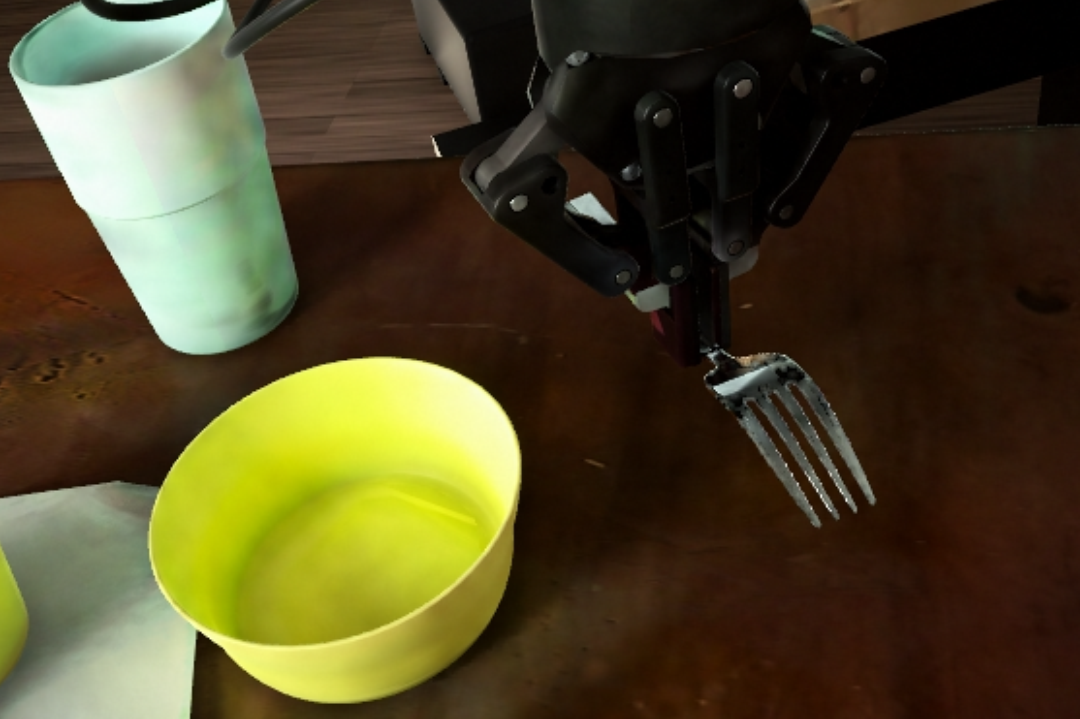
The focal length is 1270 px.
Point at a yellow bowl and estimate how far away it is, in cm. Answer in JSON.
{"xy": [268, 543], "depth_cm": 44.9}
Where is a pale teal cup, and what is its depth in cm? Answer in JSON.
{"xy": [152, 163], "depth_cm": 47.7}
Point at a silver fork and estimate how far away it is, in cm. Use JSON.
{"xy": [776, 373], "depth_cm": 38.4}
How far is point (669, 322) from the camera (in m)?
0.41
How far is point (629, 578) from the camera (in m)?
0.41
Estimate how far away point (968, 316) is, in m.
0.47
